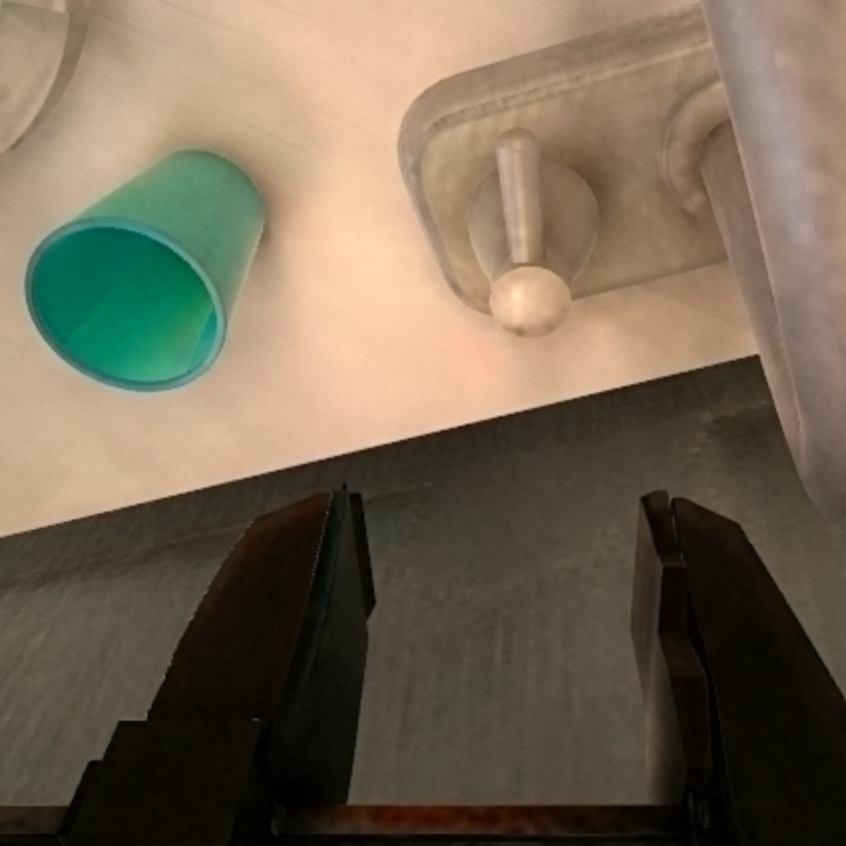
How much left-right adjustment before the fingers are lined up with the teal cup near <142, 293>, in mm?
89 millimetres left
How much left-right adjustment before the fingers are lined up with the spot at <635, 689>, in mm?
30 millimetres right
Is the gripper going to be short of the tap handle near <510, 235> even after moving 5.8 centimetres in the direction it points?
Yes
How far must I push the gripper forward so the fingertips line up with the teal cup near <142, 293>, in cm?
10.8 centimetres
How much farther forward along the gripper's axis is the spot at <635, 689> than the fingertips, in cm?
7.2 centimetres
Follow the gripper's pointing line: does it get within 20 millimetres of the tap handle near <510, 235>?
Yes
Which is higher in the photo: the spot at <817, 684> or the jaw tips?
The jaw tips
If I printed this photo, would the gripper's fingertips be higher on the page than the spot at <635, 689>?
Yes
